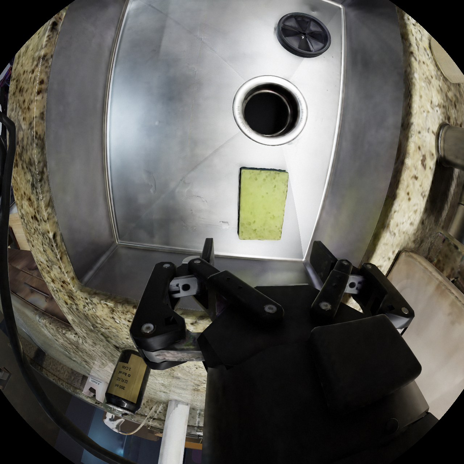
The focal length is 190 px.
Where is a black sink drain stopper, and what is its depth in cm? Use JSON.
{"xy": [293, 33], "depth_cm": 17.0}
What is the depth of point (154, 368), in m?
0.068
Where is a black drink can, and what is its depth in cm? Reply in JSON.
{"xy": [128, 391], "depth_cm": 20.0}
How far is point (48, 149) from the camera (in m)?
0.141
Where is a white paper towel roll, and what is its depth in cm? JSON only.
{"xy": [175, 410], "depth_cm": 43.2}
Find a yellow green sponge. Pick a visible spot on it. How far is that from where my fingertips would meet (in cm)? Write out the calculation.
Where the fingertips would meet: at (262, 242), depth ≈ 17.3 cm
Yellow green sponge: at (270, 197), depth ≈ 28.8 cm
Ahead = object depth - fingertip depth = 28.8 - 17.3 = 11.5 cm
Right of the fingertips ≈ 3.1 cm
Down from the fingertips ≈ -6.3 cm
Total distance = sqrt(ahead^2 + right^2 + down^2) = sqrt(11.5^2 + 3.1^2 + (-6.3)^2) = 13.5 cm
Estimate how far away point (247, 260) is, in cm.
35.0
